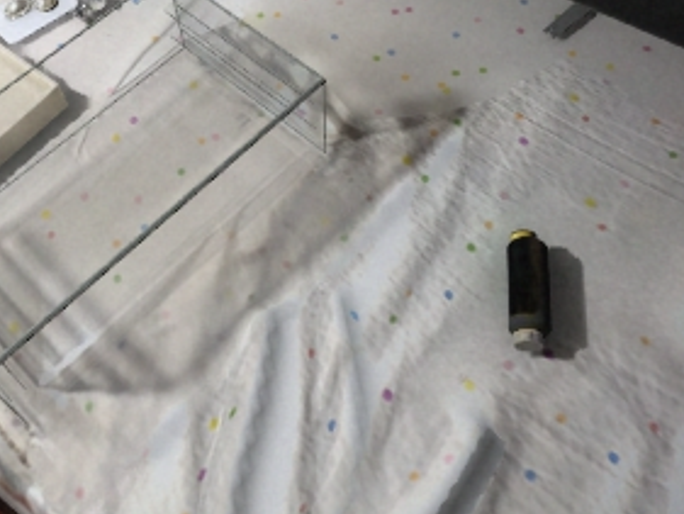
which farther the white earring card at <32, 6> or the clear plastic case at <120, 105>:
The white earring card
the black thread spool at <524, 269> distance from the clear plastic case at <120, 105>:
24.2 centimetres
Euclidean distance point <354, 378> to the white earring card at <32, 6>:
36.4 centimetres
depth reading for point <463, 320>:
49.2 centimetres
closer one (point <242, 500>, point <675, 200>):
Point <242, 500>
est. distance point <242, 500> to point <673, 473>:
21.5 centimetres
the black thread spool at <524, 269> camera distance:
48.1 centimetres
estimated 3D distance, point <675, 200> to point <463, 320>:
15.2 centimetres
